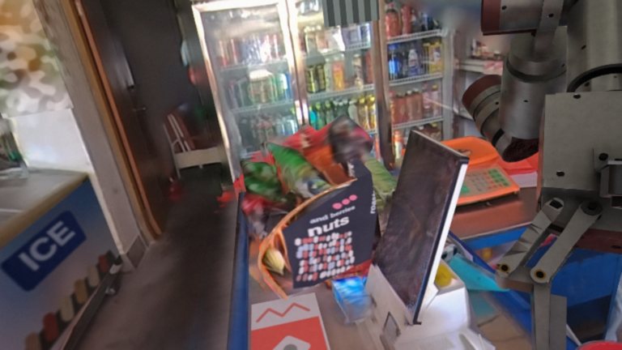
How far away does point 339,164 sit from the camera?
87.6 cm

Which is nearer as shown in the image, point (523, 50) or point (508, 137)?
point (523, 50)

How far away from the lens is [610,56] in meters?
0.248

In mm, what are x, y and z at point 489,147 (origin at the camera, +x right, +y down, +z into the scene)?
(610, -95, 1177)

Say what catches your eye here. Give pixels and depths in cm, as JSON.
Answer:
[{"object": "small blue box", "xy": [347, 296], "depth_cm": 66.6}, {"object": "black snack display", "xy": [326, 219], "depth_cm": 75.9}]

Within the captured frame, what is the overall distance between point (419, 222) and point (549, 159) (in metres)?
0.296

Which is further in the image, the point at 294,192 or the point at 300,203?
the point at 294,192

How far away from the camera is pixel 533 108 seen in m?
0.418

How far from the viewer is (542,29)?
338 mm

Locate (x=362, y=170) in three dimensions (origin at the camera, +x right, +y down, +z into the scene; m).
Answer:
(0.121, -0.010, 0.811)

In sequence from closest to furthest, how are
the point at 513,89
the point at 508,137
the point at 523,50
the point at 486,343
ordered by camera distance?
1. the point at 523,50
2. the point at 513,89
3. the point at 508,137
4. the point at 486,343

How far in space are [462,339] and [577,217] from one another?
43.3 cm

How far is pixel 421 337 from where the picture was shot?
1.871ft

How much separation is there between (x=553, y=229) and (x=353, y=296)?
484mm

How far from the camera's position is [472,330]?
0.573 m

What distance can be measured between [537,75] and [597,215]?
247 millimetres

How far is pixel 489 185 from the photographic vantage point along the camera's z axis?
106.7cm

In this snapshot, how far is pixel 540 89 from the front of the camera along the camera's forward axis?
39.2 centimetres
